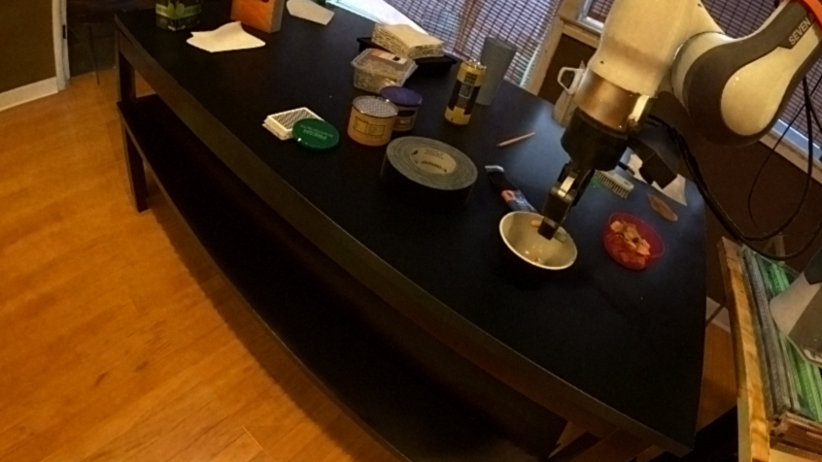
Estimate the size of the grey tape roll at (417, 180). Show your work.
Physical size ≈ 14.6 cm
Edge pixels: (383, 160), (472, 189)
Apparent size = sqrt((472 - 383)^2 + (189 - 160)^2) = 94 px
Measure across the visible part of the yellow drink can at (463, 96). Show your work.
Physical size ≈ 15.1 cm
Edge pixels: (454, 125), (475, 61)
Apparent size = sqrt((475 - 454)^2 + (125 - 61)^2) = 67 px
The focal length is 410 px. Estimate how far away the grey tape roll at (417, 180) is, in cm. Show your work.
Distance = focal length * physical size / apparent size = 410 * 14.6 / 94 = 63.7 cm
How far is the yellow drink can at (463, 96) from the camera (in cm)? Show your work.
Distance = focal length * physical size / apparent size = 410 * 15.1 / 67 = 92.4 cm
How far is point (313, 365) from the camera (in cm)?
62.5
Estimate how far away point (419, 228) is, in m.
0.584
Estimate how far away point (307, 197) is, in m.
0.559
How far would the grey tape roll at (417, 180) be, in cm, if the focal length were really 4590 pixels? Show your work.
Distance = focal length * physical size / apparent size = 4590 * 14.6 / 94 = 712.9 cm
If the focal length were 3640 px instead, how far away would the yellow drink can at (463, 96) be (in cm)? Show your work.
Distance = focal length * physical size / apparent size = 3640 * 15.1 / 67 = 820.4 cm
